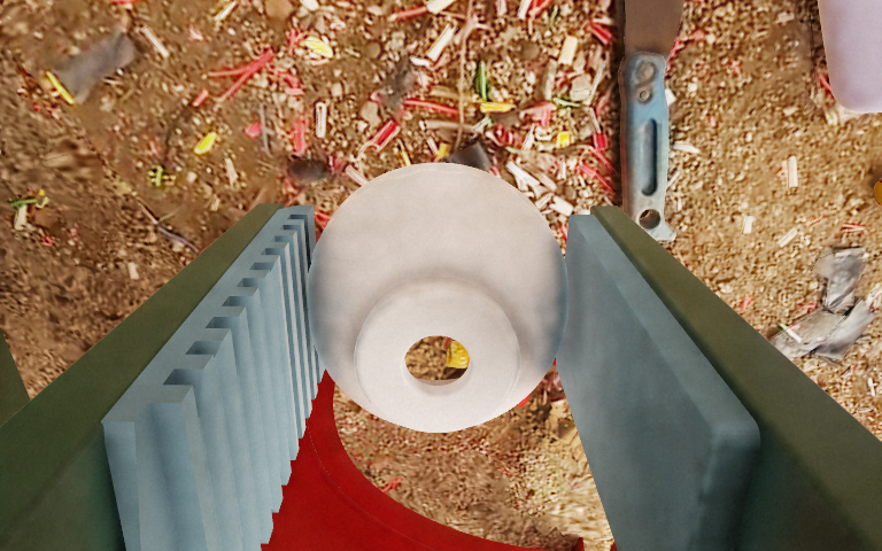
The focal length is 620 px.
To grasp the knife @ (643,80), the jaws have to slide right.
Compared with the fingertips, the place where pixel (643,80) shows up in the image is higher.
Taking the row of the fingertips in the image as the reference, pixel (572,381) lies below it.
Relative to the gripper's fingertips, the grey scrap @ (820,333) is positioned 10 inches right, 6 inches down and 11 inches forward.
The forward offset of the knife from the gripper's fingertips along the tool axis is 10 inches.
